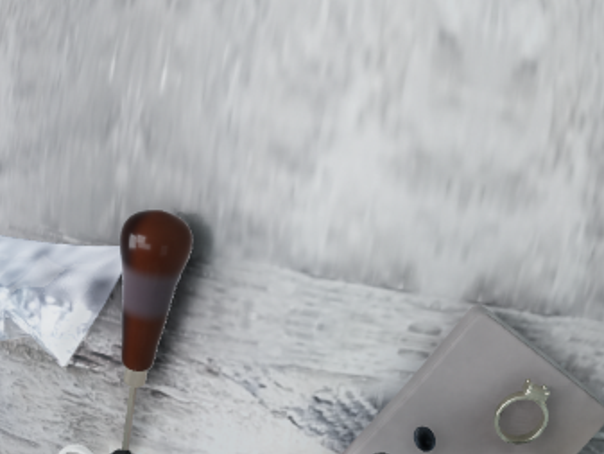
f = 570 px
Question: Work out how far the surface at 488,347 is from the camera's viewpoint.
Answer: Roughly 16.5 centimeters

Question: What's the depth of the surface at 81,282 in this frame?
Answer: Roughly 19.8 centimeters

Question: The crumpled plastic bag near 79,280 — depth?
Answer: Roughly 19.8 centimeters

Question: Does the gap between the lens and the surface at 585,435 exceed 7 centimeters? True or false?
Answer: True

Question: Quick one: depth of the ring near 536,392?
Answer: Roughly 15.8 centimeters

Question: If I'm looking through this camera, how far away is the surface at 497,377?
Answer: Roughly 16.6 centimeters

Question: What's the distance from my viewpoint to the surface at 551,444?
Answer: Roughly 16.4 centimeters

Question: what is distance of the surface at 160,320 to the camera
Answer: Roughly 18.5 centimeters

